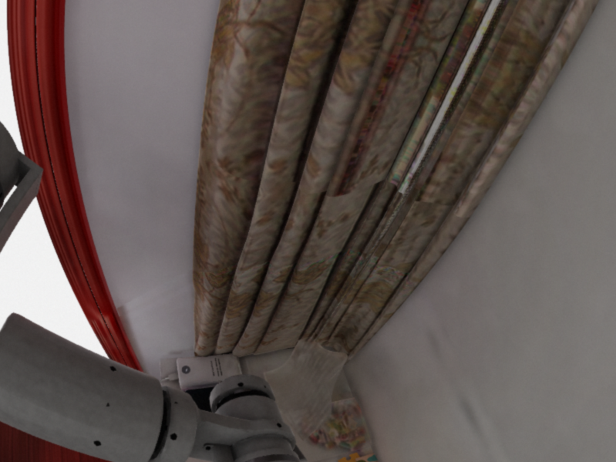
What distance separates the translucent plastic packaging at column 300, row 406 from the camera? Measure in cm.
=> Approximately 61.5 cm
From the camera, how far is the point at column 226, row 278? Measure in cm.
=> Approximately 47.4 cm
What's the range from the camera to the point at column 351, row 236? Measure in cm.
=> Approximately 49.7 cm
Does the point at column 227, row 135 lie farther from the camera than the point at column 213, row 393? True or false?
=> True
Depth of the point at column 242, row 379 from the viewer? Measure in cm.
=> Approximately 28.8 cm
